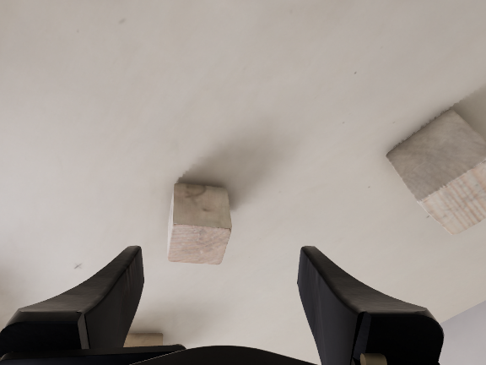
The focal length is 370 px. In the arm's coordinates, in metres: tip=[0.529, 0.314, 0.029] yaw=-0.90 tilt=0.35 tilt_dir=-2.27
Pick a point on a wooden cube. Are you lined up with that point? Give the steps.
Wooden cube: pixel (212, 220)
Going straight down, the gripper lands at: (210, 151)
Error right in the picture ≈ -0.001 m
Error up in the picture ≈ -0.029 m
Picture right, in the arm's axes = (cos(yaw), sin(yaw)) = (cos(-0.90), sin(-0.90)) = (0.622, -0.783)
Picture up, in the arm's axes = (-sin(yaw), cos(yaw)) = (0.783, 0.622)
Move = error right · picture right + error up · picture up = -0.001 · (0.622, -0.783) + (-0.029) · (0.783, 0.622) = (-0.023, -0.017) m
Target = tip + move = (0.529, 0.314) + (-0.023, -0.017) = (0.506, 0.297) m
Distance to move = √((-0.023)² + (-0.017)²) = 0.029 m
Lined up (within 0.02 m)? 0.029 ≥ 0.02, so no
